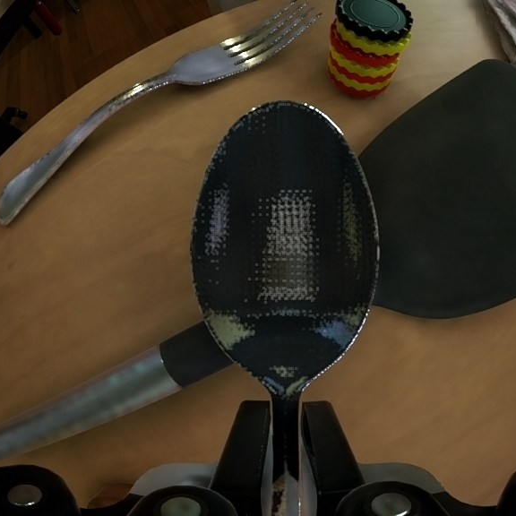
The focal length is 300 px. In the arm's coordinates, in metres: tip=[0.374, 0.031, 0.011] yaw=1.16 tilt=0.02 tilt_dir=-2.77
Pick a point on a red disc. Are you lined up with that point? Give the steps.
Red disc: at (380, 78)
Spot straight below the gripper: (285, 380)
Error right in the image ≈ 0.042 m
Error up in the image ≈ 0.127 m
Image right, in the arm's axes = (cos(yaw), sin(yaw)) = (cos(1.16), sin(1.16)) = (0.399, 0.917)
Image up, in the arm's axes = (-sin(yaw), cos(yaw)) = (-0.917, 0.399)
Move = error right · image right + error up · image up = 0.042 · (0.399, 0.917) + 0.127 · (-0.917, 0.399) = (-0.100, 0.089) m
New position = tip + move = (0.374, 0.031) + (-0.100, 0.089) = (0.274, 0.120) m
Length of the move = √((-0.100)² + 0.089²) = 0.134 m
Lined up (within 0.02 m)? 0.134 ≥ 0.02, so no
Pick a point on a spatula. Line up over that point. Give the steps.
Spatula: at (485, 237)
Spot straight below the gripper: (285, 380)
Error right in the image ≈ 0.075 m
Error up in the image ≈ 0.055 m
Image right, in the arm's axes = (cos(yaw), sin(yaw)) = (cos(1.16), sin(1.16)) = (0.399, 0.917)
Image up, in the arm's axes = (-sin(yaw), cos(yaw)) = (-0.917, 0.399)
Move = error right · image right + error up · image up = 0.075 · (0.399, 0.917) + 0.055 · (-0.917, 0.399) = (-0.021, 0.091) m
New position = tip + move = (0.374, 0.031) + (-0.021, 0.091) = (0.353, 0.122) m
Length of the move = √((-0.021)² + 0.091²) = 0.093 m
Lined up before the move (within 0.02 m)? 0.093 ≥ 0.02, so no
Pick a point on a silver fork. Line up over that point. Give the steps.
Silver fork: at (194, 73)
Spot straight below the gripper: (285, 380)
Error right in the image ≈ -0.044 m
Error up in the image ≈ 0.139 m
Image right, in the arm's axes = (cos(yaw), sin(yaw)) = (cos(1.16), sin(1.16)) = (0.399, 0.917)
Image up, in the arm's axes = (-sin(yaw), cos(yaw)) = (-0.917, 0.399)
Move = error right · image right + error up · image up = -0.044 · (0.399, 0.917) + 0.139 · (-0.917, 0.399) = (-0.145, 0.015) m
New position = tip + move = (0.374, 0.031) + (-0.145, 0.015) = (0.229, 0.046) m
Length of the move = √((-0.145)² + 0.015²) = 0.146 m
Lined up before the move (within 0.02 m)? 0.146 ≥ 0.02, so no
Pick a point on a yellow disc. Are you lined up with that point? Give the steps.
Yellow disc: at (374, 87)
Spot straight below the gripper: (285, 380)
Error right in the image ≈ 0.041 m
Error up in the image ≈ 0.127 m
Image right, in the arm's axes = (cos(yaw), sin(yaw)) = (cos(1.16), sin(1.16)) = (0.399, 0.917)
Image up, in the arm's axes = (-sin(yaw), cos(yaw)) = (-0.917, 0.399)
Move = error right · image right + error up · image up = 0.041 · (0.399, 0.917) + 0.127 · (-0.917, 0.399) = (-0.100, 0.088) m
New position = tip + move = (0.374, 0.031) + (-0.100, 0.088) = (0.274, 0.119) m
Length of the move = √((-0.100)² + 0.088²) = 0.133 m
Lined up (within 0.02 m)? 0.133 ≥ 0.02, so no
